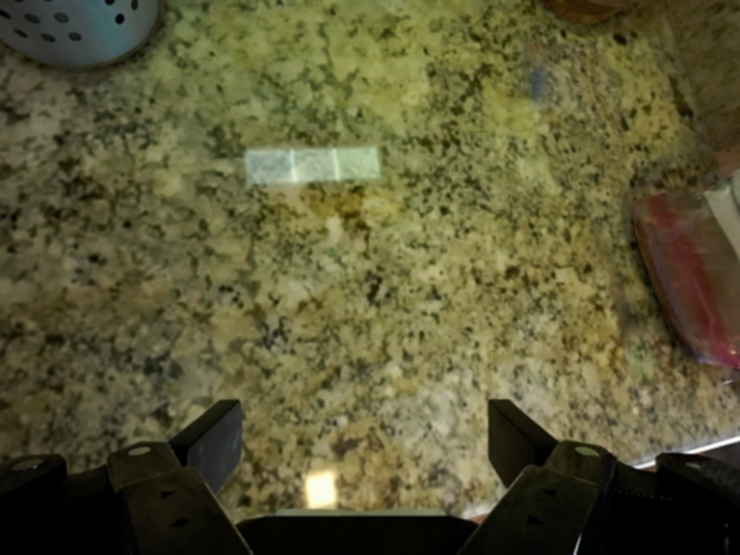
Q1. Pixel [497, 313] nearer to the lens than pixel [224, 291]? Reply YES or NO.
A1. NO

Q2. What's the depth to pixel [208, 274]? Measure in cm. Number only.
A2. 26.3

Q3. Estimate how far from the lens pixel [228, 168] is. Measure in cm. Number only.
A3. 28.1

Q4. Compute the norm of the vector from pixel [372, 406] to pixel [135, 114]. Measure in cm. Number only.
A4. 28.5

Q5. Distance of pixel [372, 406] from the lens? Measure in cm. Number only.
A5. 27.0

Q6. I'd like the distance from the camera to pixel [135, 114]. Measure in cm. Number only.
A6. 27.4

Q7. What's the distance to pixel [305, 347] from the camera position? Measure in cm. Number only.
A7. 26.8

